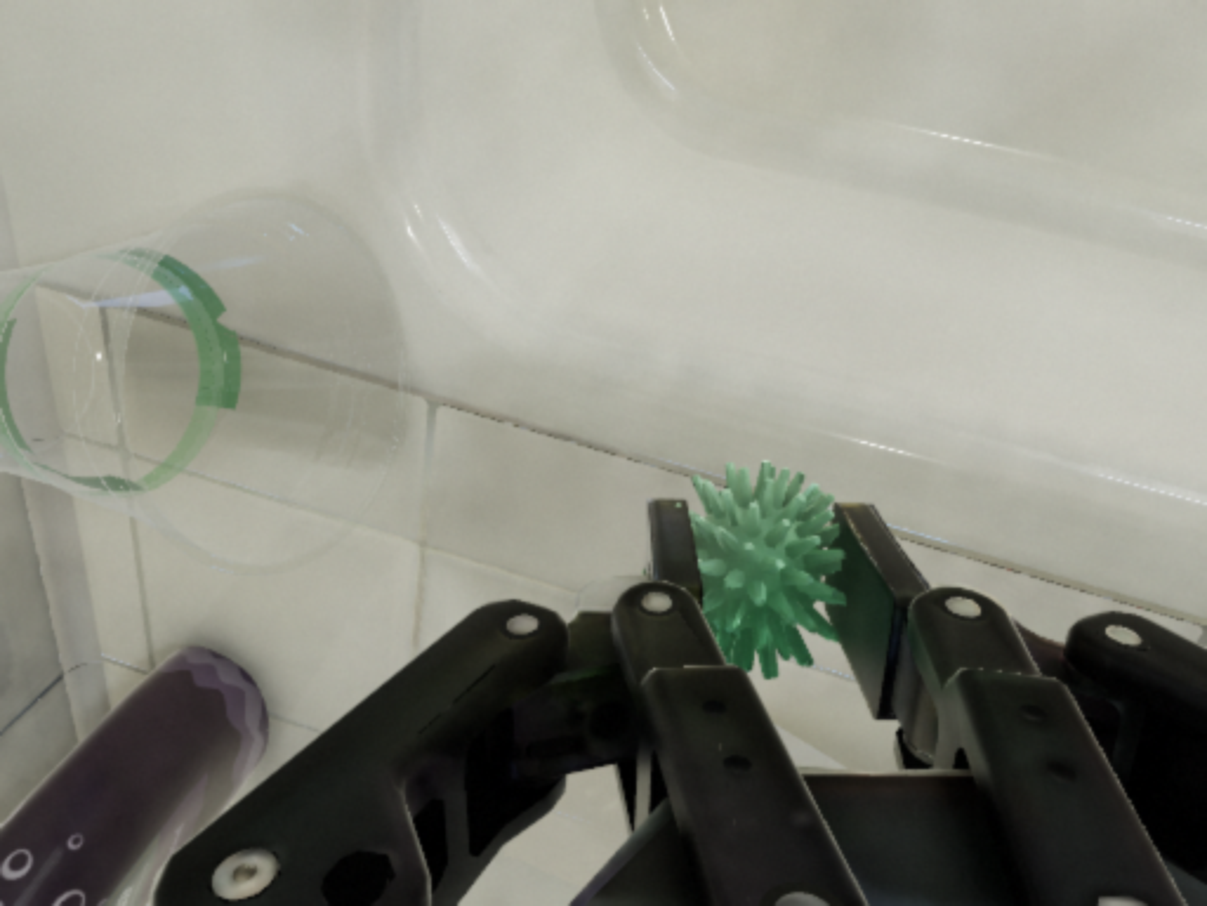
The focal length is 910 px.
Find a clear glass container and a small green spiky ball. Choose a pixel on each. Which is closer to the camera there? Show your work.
Clear glass container: pixel (255, 317), depth ≈ 26.5 cm
Small green spiky ball: pixel (772, 581), depth ≈ 15.7 cm
Depths: 15.7 < 26.5
Answer: small green spiky ball
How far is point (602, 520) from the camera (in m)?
0.276
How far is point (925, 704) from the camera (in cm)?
12.7
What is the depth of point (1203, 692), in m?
0.108
